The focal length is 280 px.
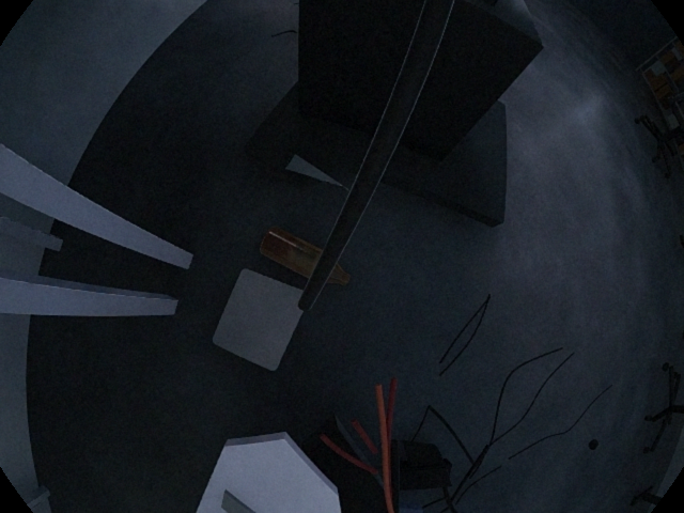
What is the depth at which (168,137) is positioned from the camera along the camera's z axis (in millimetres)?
668

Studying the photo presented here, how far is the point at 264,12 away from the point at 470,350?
1461 millimetres

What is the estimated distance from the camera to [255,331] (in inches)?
23.29

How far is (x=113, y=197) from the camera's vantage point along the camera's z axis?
0.616 metres

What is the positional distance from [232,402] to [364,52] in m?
0.808

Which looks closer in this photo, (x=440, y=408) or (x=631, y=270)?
(x=440, y=408)

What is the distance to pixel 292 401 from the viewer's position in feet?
1.935

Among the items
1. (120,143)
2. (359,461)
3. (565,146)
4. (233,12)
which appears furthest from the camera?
(565,146)

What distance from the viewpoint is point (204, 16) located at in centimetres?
78.6

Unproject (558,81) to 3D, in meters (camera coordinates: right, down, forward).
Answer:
(1.222, -0.987, 0.996)

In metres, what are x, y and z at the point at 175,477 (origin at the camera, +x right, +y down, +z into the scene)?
(-0.465, 0.618, 0.498)

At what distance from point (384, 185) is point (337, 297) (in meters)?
0.319

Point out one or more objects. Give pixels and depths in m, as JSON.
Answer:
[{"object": "brown bottle", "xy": [270, 246], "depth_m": 0.582}]

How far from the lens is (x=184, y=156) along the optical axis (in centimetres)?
66.4

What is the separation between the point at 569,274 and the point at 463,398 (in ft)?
1.941

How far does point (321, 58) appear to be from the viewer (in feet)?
1.482

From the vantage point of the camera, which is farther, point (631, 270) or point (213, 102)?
point (631, 270)

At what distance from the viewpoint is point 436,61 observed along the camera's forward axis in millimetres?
384
